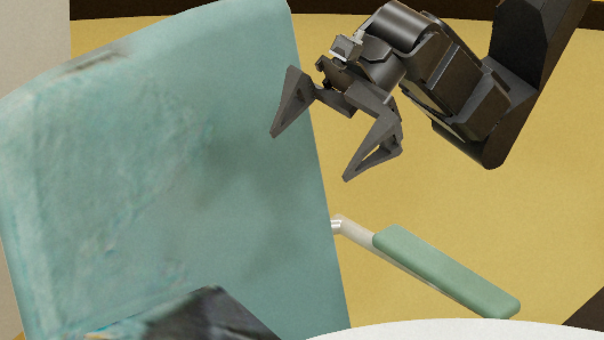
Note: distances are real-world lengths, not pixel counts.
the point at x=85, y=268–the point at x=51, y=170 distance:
14 centimeters
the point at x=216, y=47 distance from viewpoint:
279 centimeters
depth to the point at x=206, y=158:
281 centimeters
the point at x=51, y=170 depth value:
265 centimeters
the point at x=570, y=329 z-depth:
253 centimeters
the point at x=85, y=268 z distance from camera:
271 centimeters
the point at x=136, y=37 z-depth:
273 centimeters
